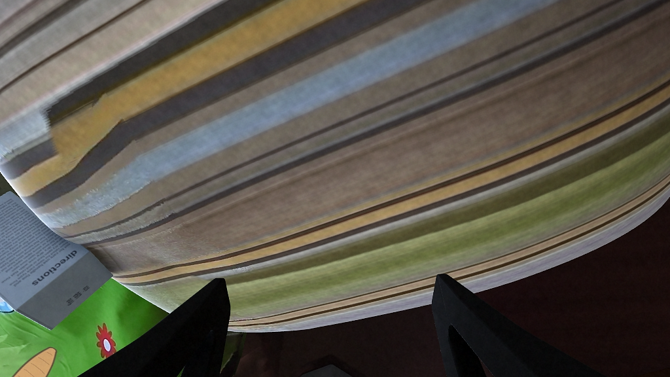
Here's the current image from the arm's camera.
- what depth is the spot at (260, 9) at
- 12.6 centimetres
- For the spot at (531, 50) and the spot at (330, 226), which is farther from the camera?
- The spot at (330, 226)
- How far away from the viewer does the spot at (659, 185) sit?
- 20.5 centimetres
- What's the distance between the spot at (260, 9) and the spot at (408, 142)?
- 8.1 centimetres
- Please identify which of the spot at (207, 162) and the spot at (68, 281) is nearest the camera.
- The spot at (207, 162)
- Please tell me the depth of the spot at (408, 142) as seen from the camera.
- 15.3 centimetres
